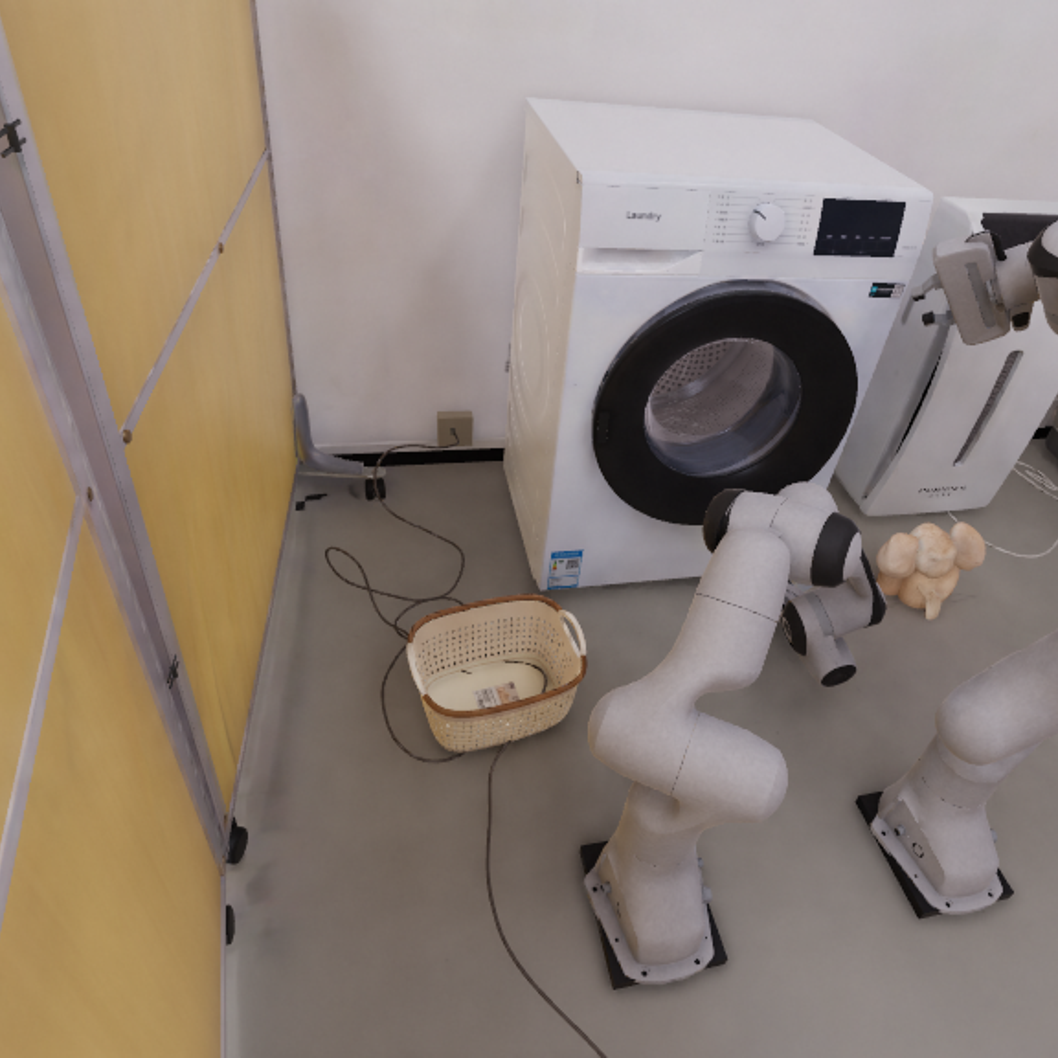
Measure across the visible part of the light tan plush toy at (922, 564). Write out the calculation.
Physical span ≈ 21.1 cm
Opposite edges: (897, 594), (958, 523)
Span in pixels = sqrt((958 - 897)^2 + (594 - 523)^2) = 94 px
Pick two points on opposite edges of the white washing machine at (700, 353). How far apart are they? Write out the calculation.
Physical span ≈ 71.9 cm
Opposite edges: (510, 342), (876, 364)
Span in pixels = sqrt((876 - 510)^2 + (364 - 342)^2) = 367 px
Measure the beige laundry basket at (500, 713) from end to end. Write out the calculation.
Physical span ≈ 29.2 cm
Opposite edges: (419, 690), (585, 648)
Span in pixels = sqrt((585 - 419)^2 + (690 - 648)^2) = 171 px
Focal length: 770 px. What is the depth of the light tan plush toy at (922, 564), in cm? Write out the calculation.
Distance = focal length * physical span / span in pixels = 770 * 21.1 / 94 = 172.8 cm
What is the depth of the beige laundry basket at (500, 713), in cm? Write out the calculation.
Distance = focal length * physical span / span in pixels = 770 * 29.2 / 171 = 131.5 cm
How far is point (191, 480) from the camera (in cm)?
92.7
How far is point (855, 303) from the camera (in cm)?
131.6
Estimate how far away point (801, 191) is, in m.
1.19
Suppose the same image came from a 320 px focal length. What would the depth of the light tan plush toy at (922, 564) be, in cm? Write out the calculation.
Distance = focal length * physical span / span in pixels = 320 * 21.1 / 94 = 71.8 cm
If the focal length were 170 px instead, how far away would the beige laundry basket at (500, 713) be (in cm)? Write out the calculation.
Distance = focal length * physical span / span in pixels = 170 * 29.2 / 171 = 29.0 cm
